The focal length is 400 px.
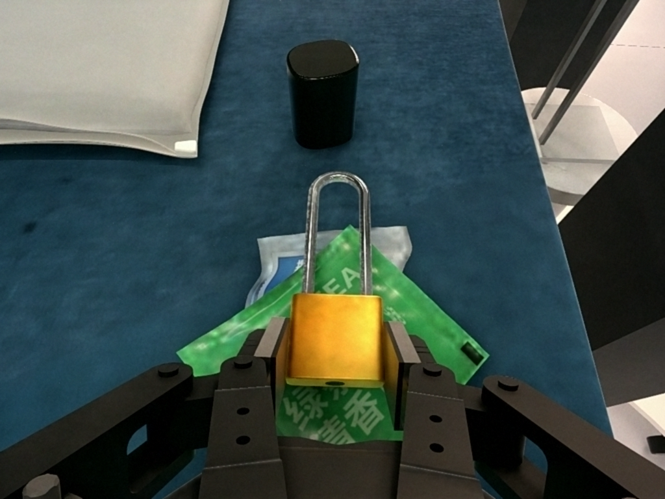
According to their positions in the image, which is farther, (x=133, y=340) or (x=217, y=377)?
(x=133, y=340)

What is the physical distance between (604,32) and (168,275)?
0.715m

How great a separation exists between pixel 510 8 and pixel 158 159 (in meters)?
0.650

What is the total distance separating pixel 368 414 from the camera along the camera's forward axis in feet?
0.511

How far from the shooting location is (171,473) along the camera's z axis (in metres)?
0.100

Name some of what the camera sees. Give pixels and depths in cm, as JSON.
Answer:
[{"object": "yellow padlock", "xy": [340, 342], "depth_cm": 14.6}, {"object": "black cylinder", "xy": [317, 99], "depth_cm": 21.2}]

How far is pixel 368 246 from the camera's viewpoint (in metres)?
0.172

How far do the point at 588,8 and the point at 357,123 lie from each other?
0.541m

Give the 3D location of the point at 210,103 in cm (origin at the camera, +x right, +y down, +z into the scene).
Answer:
(-7.9, -9.5, 26.4)

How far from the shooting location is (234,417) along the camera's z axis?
0.257 ft

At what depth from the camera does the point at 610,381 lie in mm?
423

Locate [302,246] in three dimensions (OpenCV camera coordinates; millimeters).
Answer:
(-15, -2, 211)

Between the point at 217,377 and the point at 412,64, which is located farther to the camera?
the point at 412,64

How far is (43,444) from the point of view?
7.6 centimetres

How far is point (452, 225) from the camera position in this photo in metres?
0.221

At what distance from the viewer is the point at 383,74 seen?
28.1cm

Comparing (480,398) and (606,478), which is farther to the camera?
(480,398)
